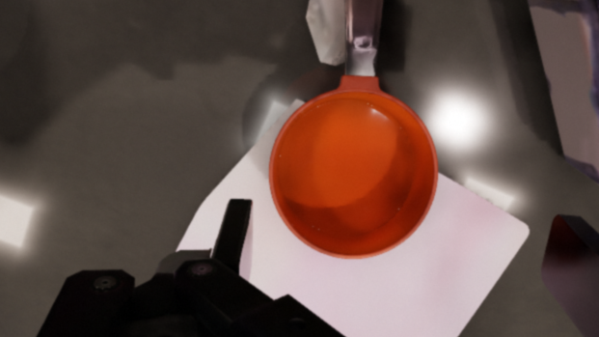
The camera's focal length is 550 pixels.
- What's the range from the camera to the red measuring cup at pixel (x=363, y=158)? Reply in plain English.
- Depth: 26.5cm.
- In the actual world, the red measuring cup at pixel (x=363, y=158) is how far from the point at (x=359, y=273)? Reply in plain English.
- 6.8cm or so.
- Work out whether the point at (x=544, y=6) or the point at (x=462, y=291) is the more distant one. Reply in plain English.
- The point at (x=462, y=291) is further away.
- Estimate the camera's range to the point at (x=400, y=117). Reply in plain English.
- Depth: 25.2cm.
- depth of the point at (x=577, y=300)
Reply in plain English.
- 14.2cm from the camera.
